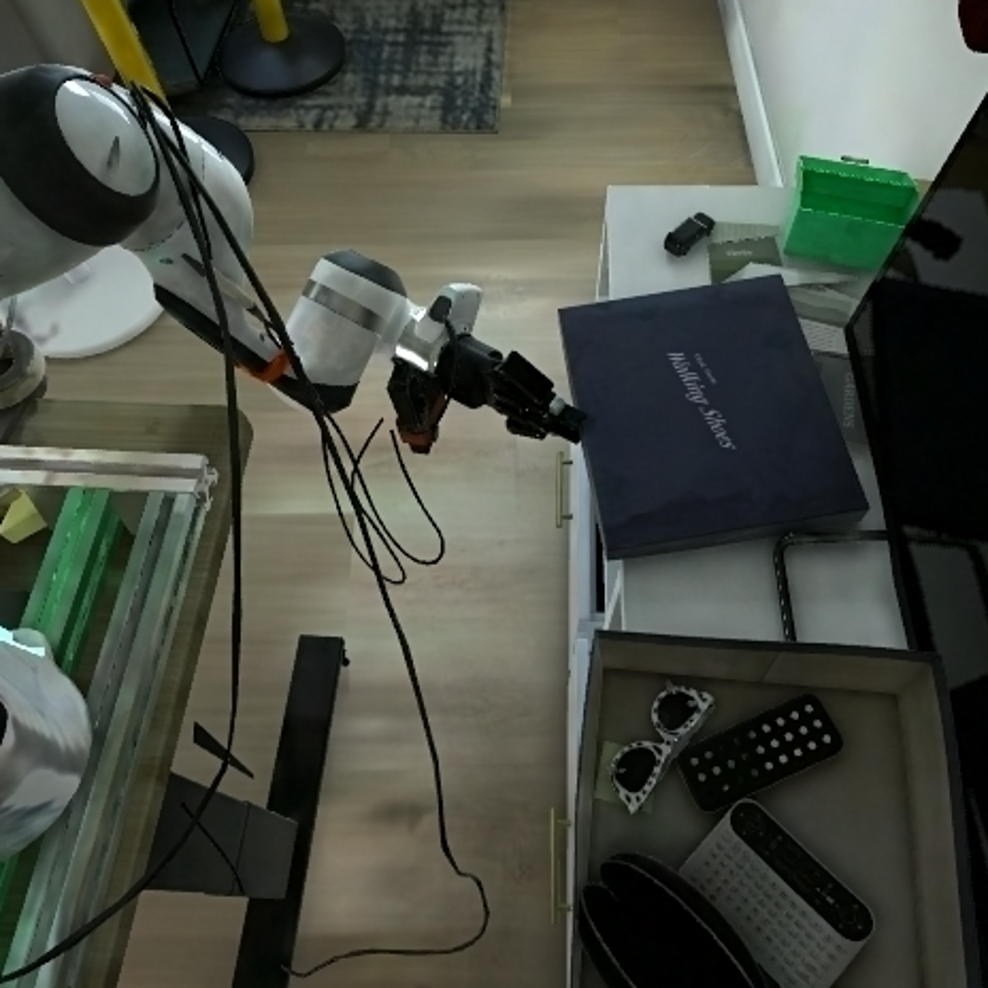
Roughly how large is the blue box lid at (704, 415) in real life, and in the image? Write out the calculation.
Actual size ≈ 27.2 cm
Edges: (579, 437), (828, 395)
Size in pixels = sqrt((828 - 579)^2 + (437 - 395)^2) = 253 px
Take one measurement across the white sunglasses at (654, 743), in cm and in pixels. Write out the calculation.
Actual size ≈ 11.7 cm
Edges: (617, 796), (694, 689)
Size in pixels = sqrt((694 - 617)^2 + (796 - 689)^2) = 132 px
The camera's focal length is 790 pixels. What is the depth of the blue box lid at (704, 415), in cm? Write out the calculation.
Depth = focal length * actual size / size in pixels = 790 * 27.2 / 253 = 84.9 cm
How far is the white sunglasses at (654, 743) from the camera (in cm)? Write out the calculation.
Depth = focal length * actual size / size in pixels = 790 * 11.7 / 132 = 70.0 cm
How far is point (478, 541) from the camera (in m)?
1.464
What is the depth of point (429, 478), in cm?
152.9
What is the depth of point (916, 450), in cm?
72.8
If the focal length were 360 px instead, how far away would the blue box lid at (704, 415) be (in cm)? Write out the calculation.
Depth = focal length * actual size / size in pixels = 360 * 27.2 / 253 = 38.7 cm
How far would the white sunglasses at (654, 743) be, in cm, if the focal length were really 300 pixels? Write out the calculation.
Depth = focal length * actual size / size in pixels = 300 * 11.7 / 132 = 26.6 cm
